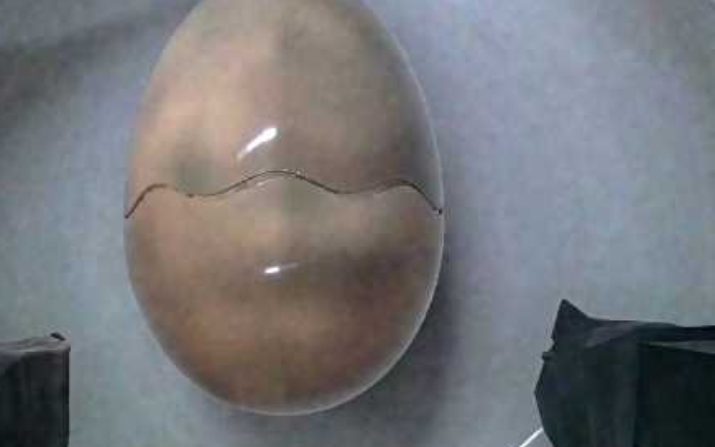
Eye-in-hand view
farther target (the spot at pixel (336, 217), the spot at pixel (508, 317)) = spot at pixel (508, 317)
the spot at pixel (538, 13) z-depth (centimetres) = 14.4
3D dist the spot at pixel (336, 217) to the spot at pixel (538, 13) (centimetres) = 6.0
